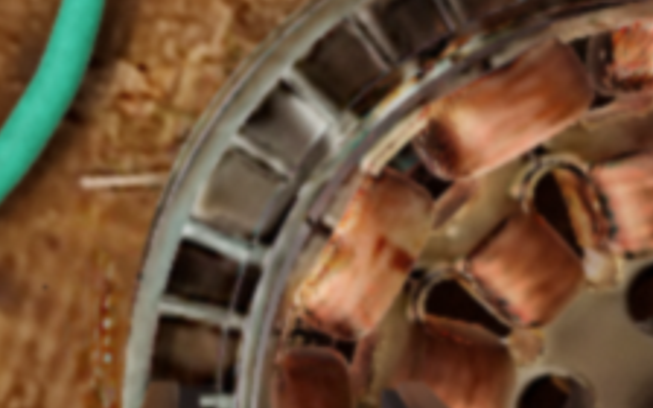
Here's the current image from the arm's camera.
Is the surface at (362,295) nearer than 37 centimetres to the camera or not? yes
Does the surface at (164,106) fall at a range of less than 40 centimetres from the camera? yes
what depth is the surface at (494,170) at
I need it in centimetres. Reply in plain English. 20.0 centimetres.
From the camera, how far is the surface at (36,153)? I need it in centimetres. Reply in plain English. 24.7 centimetres or so.
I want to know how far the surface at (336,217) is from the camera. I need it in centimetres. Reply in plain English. 19.8 centimetres from the camera.
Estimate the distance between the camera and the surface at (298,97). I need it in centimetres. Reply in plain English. Roughly 21.8 centimetres from the viewpoint.
